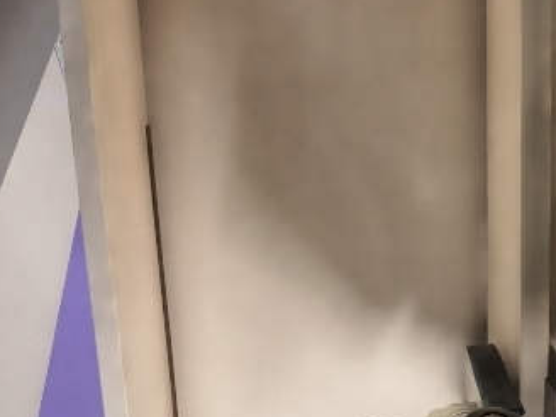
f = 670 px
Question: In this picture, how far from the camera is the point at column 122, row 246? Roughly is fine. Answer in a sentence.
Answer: The depth at the point at column 122, row 246 is 6 in.

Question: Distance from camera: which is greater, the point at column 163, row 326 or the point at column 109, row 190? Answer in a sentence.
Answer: Of the point at column 163, row 326 and the point at column 109, row 190, the one with the larger depth is the point at column 163, row 326.

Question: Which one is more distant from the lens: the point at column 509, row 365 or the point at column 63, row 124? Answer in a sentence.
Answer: Of the two, the point at column 509, row 365 and the point at column 63, row 124, the farther is the point at column 63, row 124.

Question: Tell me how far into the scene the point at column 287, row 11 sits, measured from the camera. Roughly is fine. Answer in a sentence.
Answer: Along the camera's viewing axis, the point at column 287, row 11 is 6 in out.

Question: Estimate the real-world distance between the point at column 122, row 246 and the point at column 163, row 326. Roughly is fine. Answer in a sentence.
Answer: Taking depth into account, the point at column 122, row 246 and the point at column 163, row 326 are 1 in apart.

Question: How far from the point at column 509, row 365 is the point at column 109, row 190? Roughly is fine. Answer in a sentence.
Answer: Taking depth into account, the point at column 109, row 190 and the point at column 509, row 365 are 4 in apart.

